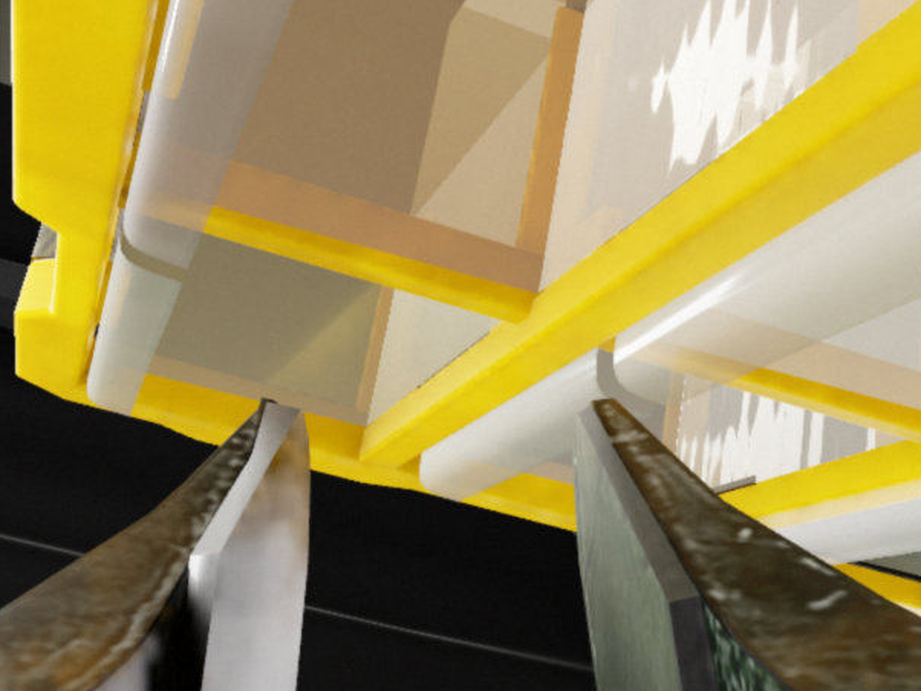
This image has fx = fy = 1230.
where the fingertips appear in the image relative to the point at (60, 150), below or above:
below
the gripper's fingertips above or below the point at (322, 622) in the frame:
above
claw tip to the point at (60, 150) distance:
8.0 centimetres
